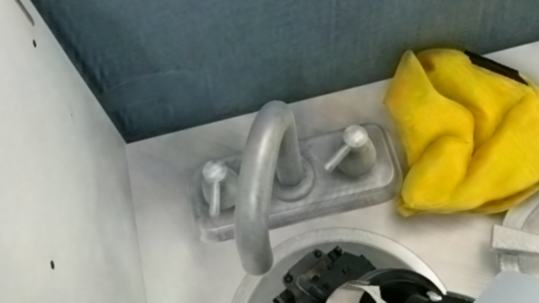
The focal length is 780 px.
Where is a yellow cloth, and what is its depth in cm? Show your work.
Position in the image: (484, 147)
Edge pixels: (473, 53), (478, 213)
Apparent size = sqrt((478 - 473)^2 + (213 - 53)^2) = 160 px
Physical size ≈ 11.7 cm
Distance = focal length * physical size / apparent size = 780 * 11.7 / 160 = 57.0 cm
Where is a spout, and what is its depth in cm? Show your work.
Position in the image: (251, 243)
Edge pixels: (251, 274), (285, 103)
Apparent size = sqrt((285 - 251)^2 + (274 - 103)^2) = 174 px
Physical size ≈ 10.2 cm
Distance = focal length * physical size / apparent size = 780 * 10.2 / 174 = 45.7 cm
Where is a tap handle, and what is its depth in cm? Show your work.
Position in the image: (221, 183)
Edge pixels: (218, 214), (221, 161)
Apparent size = sqrt((221 - 218)^2 + (214 - 161)^2) = 53 px
Physical size ≈ 3.7 cm
Distance = focal length * physical size / apparent size = 780 * 3.7 / 53 = 54.5 cm
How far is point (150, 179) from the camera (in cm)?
60.5
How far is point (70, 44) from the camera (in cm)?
49.2
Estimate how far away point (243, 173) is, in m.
0.424
